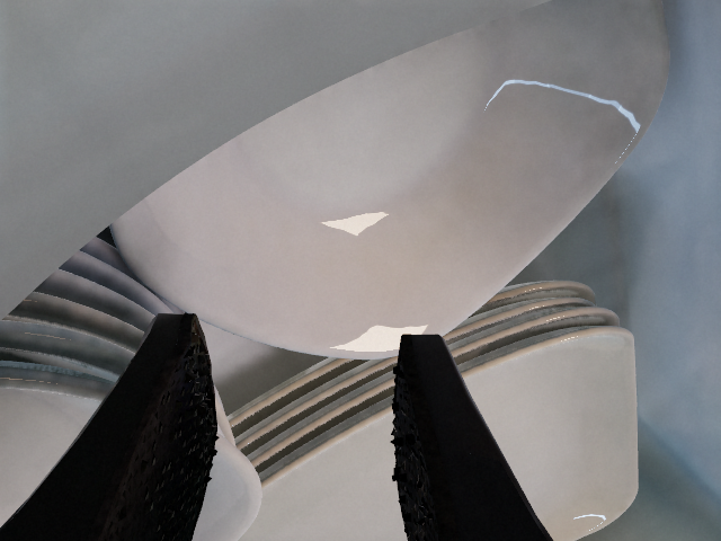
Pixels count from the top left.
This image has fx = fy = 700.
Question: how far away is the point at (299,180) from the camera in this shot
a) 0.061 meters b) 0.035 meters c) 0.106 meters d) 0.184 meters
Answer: d)

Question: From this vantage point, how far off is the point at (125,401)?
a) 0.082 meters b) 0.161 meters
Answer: a)

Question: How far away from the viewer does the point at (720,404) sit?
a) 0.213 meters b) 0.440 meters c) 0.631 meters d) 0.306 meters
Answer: d)

